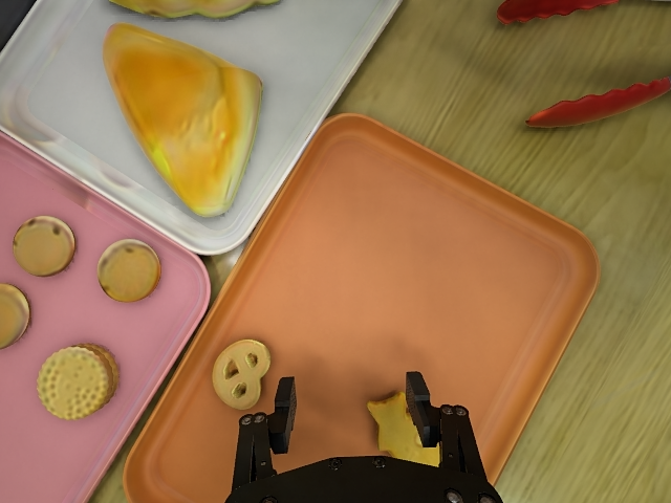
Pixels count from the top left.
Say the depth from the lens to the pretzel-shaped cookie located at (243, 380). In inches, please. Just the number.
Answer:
8.1
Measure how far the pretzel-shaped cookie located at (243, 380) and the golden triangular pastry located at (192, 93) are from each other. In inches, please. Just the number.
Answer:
7.3
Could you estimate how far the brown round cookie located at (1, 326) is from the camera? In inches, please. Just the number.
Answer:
8.3
